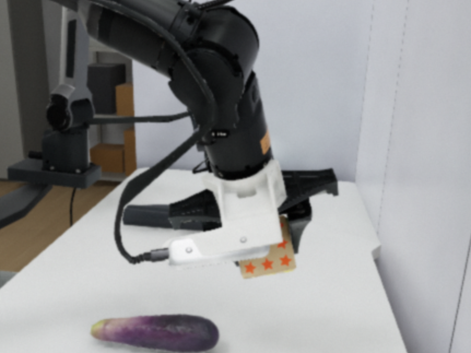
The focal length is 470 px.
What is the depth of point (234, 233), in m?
0.38
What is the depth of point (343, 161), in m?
1.26
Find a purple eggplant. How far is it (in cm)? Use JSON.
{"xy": [156, 334], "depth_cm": 55.4}
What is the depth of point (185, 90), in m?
0.35
